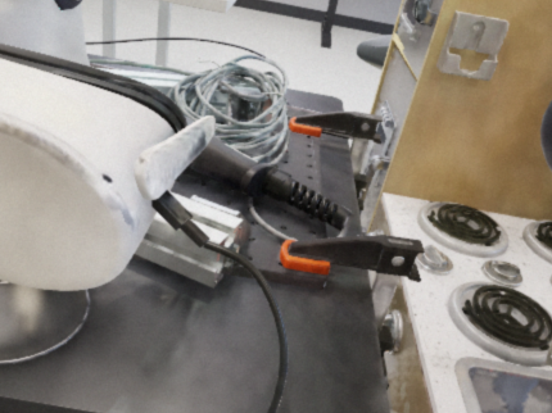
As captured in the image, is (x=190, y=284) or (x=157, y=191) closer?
(x=157, y=191)

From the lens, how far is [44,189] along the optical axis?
23.2 centimetres

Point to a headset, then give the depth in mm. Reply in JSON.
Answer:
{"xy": [62, 158], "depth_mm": 222}

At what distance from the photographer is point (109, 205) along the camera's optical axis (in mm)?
234

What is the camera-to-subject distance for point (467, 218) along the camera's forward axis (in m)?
0.830

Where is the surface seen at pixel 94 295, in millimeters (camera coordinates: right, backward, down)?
(-126, -365, 62)

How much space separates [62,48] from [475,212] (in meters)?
0.646

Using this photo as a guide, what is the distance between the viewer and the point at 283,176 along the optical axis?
1.549 feet

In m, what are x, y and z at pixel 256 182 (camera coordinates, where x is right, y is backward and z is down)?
(-0.017, -0.462, -0.020)

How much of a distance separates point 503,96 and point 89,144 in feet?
2.322

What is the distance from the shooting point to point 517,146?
0.835m

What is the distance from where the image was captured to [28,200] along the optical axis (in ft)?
0.778

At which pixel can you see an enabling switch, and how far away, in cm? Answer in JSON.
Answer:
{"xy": [232, 172], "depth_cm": 47.2}

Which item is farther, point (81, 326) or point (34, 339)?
point (81, 326)

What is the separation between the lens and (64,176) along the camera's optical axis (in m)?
0.226

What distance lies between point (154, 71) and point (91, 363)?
1.771ft

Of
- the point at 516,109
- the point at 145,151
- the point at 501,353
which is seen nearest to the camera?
the point at 145,151

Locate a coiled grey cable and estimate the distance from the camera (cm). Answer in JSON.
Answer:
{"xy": [277, 98], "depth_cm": 59.8}

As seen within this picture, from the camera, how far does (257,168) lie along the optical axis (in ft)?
1.507

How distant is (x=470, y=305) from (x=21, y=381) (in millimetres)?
504
